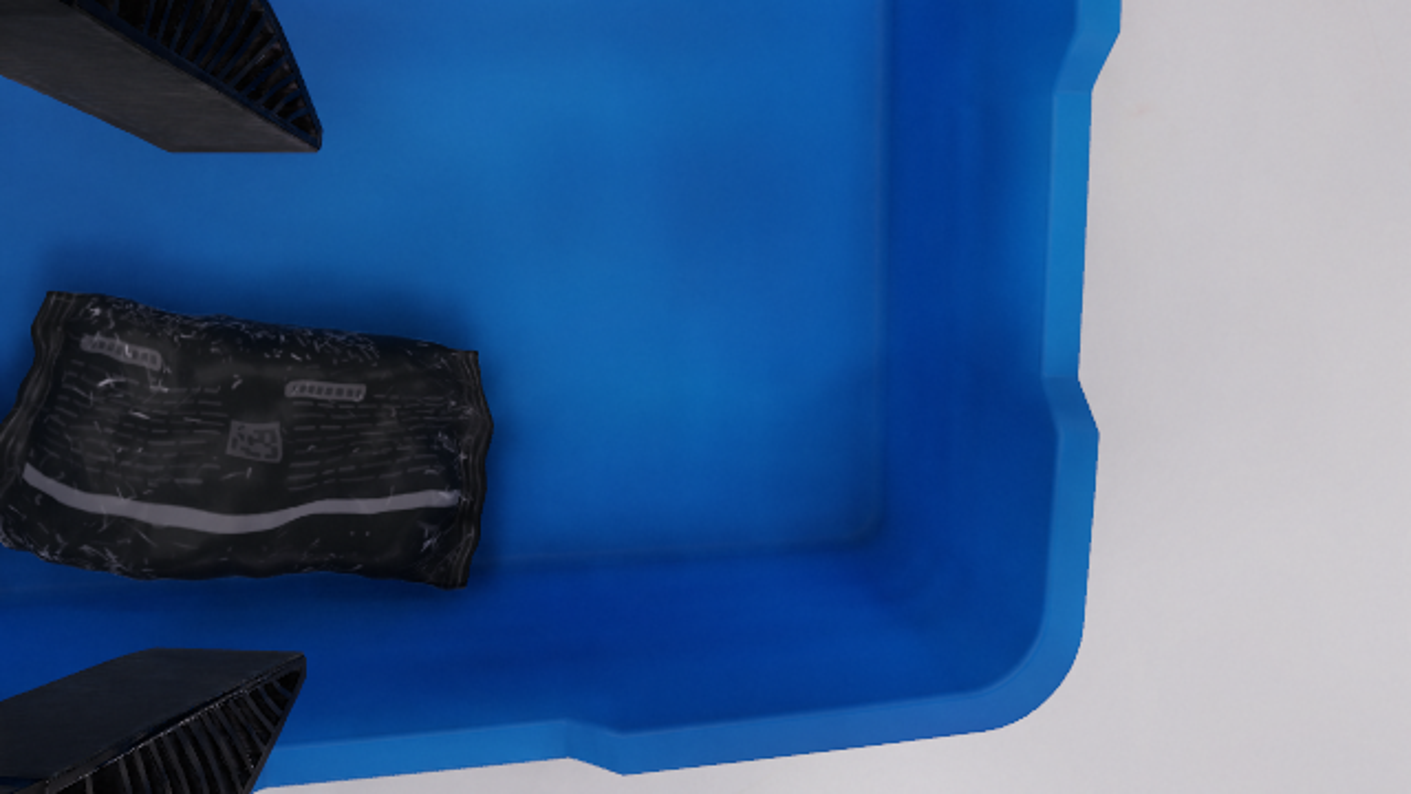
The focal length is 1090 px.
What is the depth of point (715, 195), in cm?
30.9
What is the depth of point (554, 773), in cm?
33.1
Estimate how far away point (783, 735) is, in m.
0.255
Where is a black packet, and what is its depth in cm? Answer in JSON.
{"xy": [157, 422], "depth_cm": 26.9}
